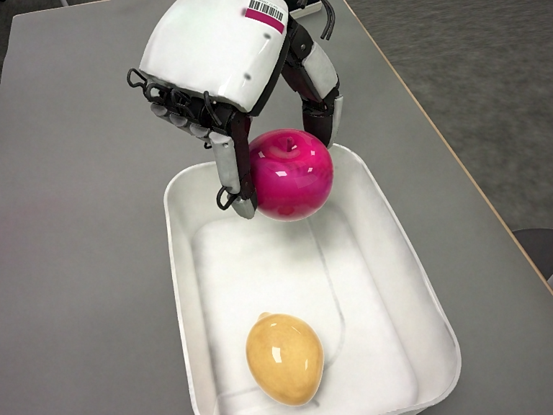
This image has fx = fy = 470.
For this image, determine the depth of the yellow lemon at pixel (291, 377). Roughly 15.0 inches
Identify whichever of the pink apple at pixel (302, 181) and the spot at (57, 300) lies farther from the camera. The spot at (57, 300)
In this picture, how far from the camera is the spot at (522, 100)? Roughly 74.1 inches
